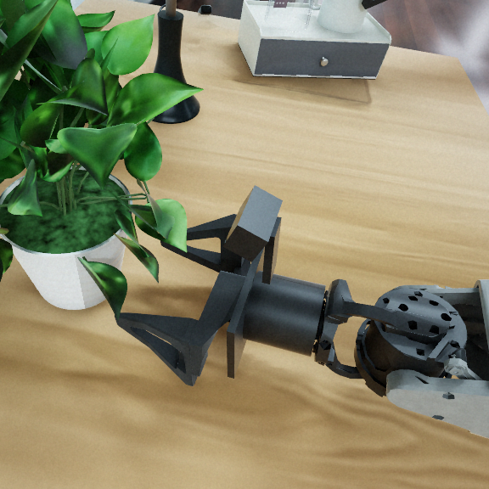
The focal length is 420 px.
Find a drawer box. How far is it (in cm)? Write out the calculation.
Pixel: (322, 55)
Edge pixels: (238, 36), (386, 52)
Apparent size = sqrt((386 - 238)^2 + (52 - 36)^2) = 149 px
Actual size ≈ 26.3 cm
Depth = focal length * actual size / apparent size = 420 * 26.3 / 149 = 74.1 cm
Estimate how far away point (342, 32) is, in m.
0.722
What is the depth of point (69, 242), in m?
0.323
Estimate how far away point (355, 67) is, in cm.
75.2
